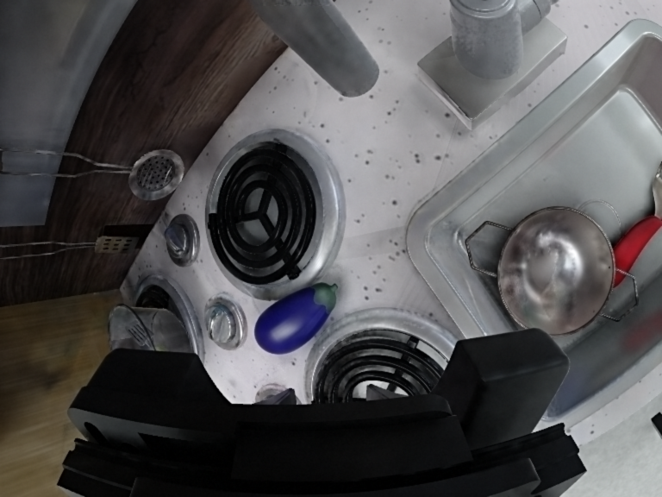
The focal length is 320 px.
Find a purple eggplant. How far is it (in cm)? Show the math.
Pixel: (278, 322)
Edge pixels: (285, 296), (312, 337)
Span in the image = √((312 - 285)² + (337 - 296)²) = 49 px
Actual span ≈ 3.3 cm
Distance from the camera = focal length · actual span / span in the image = 320 · 3.3 / 49 = 21.6 cm
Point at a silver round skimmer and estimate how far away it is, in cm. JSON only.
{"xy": [153, 193], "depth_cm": 25.9}
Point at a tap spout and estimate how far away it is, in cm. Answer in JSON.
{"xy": [336, 57], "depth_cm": 7.3}
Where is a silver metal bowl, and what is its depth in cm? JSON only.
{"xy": [552, 275], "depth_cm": 20.8}
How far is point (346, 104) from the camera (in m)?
0.210
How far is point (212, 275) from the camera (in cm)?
28.2
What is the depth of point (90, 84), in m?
0.149
